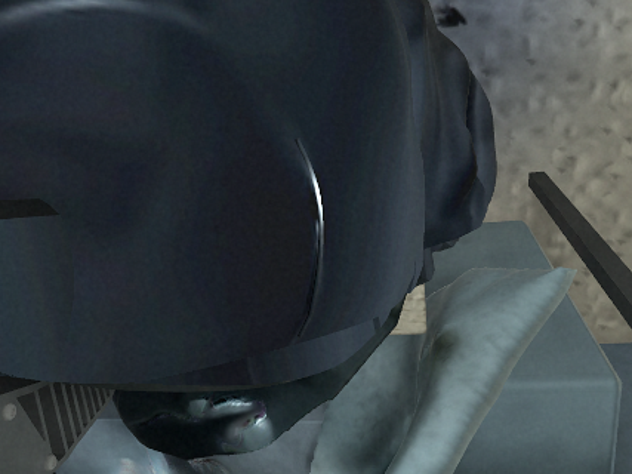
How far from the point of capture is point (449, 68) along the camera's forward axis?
0.37 m

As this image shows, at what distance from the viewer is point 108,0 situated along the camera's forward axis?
4.56 inches

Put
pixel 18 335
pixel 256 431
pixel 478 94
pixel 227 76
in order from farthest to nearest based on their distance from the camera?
pixel 256 431 > pixel 478 94 > pixel 227 76 > pixel 18 335

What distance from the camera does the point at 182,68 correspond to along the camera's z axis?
0.406 feet

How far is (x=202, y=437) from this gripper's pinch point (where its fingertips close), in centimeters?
64.5

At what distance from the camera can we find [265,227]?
137mm

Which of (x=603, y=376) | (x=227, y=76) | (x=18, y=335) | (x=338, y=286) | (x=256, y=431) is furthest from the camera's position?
(x=603, y=376)

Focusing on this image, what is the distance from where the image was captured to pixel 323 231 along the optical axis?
15.3 centimetres

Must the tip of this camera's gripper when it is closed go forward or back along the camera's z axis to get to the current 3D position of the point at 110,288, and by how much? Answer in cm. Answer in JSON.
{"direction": "back", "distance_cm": 6.9}

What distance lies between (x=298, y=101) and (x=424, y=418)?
0.63 m

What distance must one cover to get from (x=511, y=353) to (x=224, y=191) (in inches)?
27.58

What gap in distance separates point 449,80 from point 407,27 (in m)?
0.10

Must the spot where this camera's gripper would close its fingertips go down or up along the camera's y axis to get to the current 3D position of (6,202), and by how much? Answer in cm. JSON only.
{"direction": "up", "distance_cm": 2.2}

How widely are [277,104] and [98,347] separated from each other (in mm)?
71

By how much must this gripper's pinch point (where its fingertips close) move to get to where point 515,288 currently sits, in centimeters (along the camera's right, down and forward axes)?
(35.5, 5.7, 62.7)

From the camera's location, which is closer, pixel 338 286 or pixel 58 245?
pixel 58 245

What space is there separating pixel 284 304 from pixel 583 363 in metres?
0.91

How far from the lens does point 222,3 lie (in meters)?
0.13

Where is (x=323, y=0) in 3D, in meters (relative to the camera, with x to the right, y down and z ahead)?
(0.002, -0.062, 0.148)

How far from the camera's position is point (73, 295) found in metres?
0.11

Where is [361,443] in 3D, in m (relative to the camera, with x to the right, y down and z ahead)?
(0.074, 0.332, 0.913)

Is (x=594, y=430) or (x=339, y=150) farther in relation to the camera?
(x=594, y=430)

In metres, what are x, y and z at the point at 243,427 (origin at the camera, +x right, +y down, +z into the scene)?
(-0.099, 0.259, 0.775)

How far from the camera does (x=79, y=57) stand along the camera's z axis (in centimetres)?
11.2

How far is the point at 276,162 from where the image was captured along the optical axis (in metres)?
0.14
